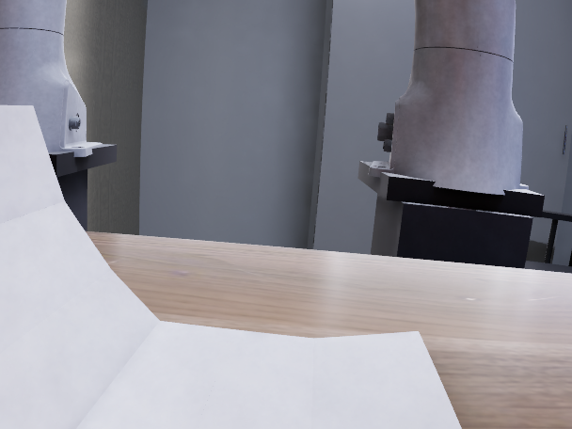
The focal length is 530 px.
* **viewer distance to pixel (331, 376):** 0.12m
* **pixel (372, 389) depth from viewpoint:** 0.12m
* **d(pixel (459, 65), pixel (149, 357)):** 0.46m
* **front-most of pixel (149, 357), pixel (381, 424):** pixel (381, 424)
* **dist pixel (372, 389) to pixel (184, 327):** 0.06m
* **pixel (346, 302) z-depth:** 0.19m
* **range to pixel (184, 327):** 0.15m
